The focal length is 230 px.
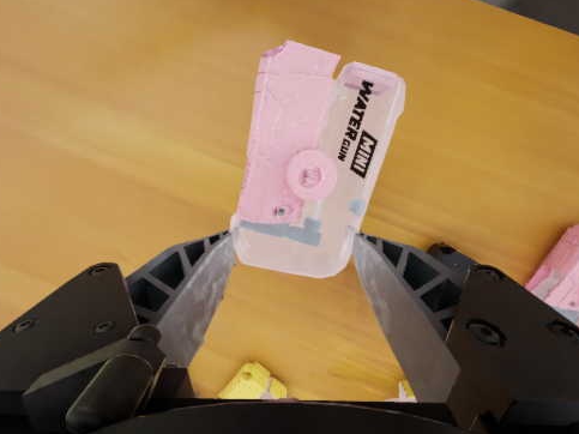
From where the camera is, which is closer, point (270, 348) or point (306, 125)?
point (306, 125)

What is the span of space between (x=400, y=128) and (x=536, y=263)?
6.87 inches

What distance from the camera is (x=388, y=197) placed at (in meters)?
0.21

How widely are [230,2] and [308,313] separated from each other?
0.980 ft

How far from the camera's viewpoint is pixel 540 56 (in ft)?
0.59

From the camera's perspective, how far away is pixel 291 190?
0.09 metres

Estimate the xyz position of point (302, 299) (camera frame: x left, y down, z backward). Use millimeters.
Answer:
(-14, 87, -244)

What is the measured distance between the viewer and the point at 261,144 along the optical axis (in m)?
0.09

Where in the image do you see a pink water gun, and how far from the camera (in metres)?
(333, 148), 0.093 metres

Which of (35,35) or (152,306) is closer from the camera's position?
(152,306)

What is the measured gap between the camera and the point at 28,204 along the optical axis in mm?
259

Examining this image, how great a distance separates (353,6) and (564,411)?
250 millimetres

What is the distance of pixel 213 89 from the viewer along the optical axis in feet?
0.69

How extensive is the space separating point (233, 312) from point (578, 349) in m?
0.26

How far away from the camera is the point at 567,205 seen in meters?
0.20

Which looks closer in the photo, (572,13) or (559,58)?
(559,58)

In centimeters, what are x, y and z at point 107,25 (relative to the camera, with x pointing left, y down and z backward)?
(16.8, -17.6, -21.0)

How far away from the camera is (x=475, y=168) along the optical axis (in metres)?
0.20
